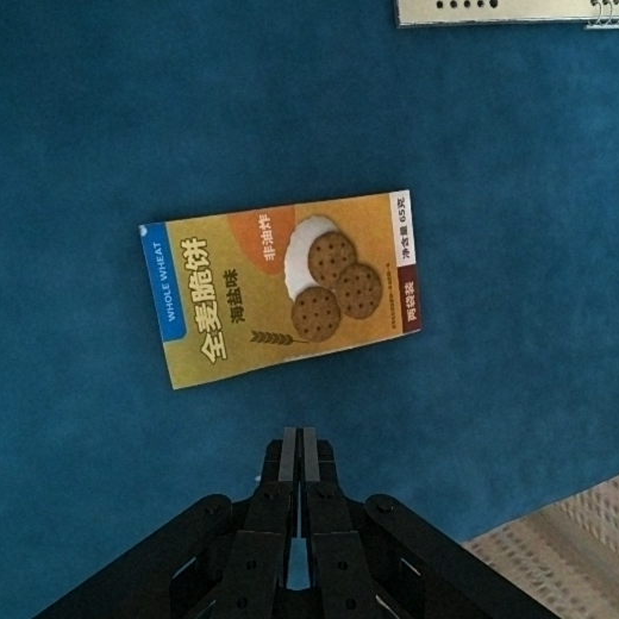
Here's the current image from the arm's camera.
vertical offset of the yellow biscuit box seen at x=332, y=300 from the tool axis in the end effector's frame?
up by 0.057 meters
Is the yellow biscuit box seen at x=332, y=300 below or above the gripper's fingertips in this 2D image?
above
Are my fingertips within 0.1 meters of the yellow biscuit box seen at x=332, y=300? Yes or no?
yes
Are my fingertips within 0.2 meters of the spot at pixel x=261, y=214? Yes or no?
yes
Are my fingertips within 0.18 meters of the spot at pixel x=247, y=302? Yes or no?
yes
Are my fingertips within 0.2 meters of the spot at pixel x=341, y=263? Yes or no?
yes
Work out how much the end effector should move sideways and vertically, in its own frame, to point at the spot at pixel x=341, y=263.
right by 0.024 meters and up by 0.078 meters
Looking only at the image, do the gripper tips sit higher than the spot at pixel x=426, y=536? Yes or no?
yes
